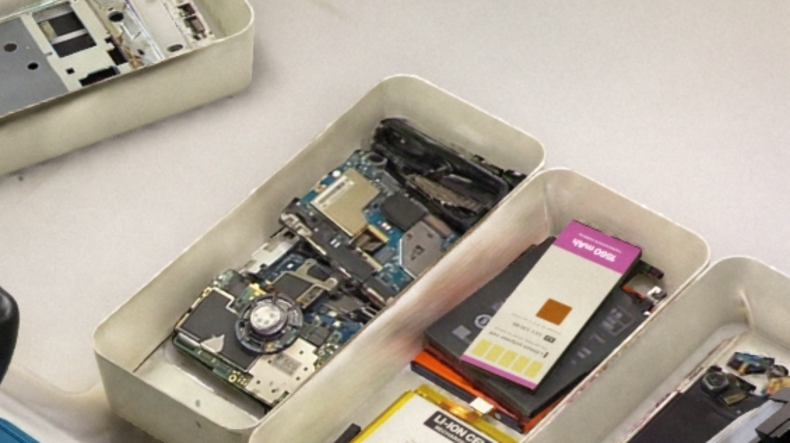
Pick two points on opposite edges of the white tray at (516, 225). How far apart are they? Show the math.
Physical size ≈ 7.8 cm
Edges: (397, 300), (541, 426)
Apparent size = sqrt((541 - 397)^2 + (426 - 300)^2) = 191 px
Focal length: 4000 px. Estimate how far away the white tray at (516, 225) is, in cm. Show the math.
Distance = focal length * physical size / apparent size = 4000 * 7.8 / 191 = 163.4 cm
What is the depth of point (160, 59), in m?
1.768
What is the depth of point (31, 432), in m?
1.646
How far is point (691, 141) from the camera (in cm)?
174.4
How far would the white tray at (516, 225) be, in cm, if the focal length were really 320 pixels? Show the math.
Distance = focal length * physical size / apparent size = 320 * 7.8 / 191 = 13.1 cm
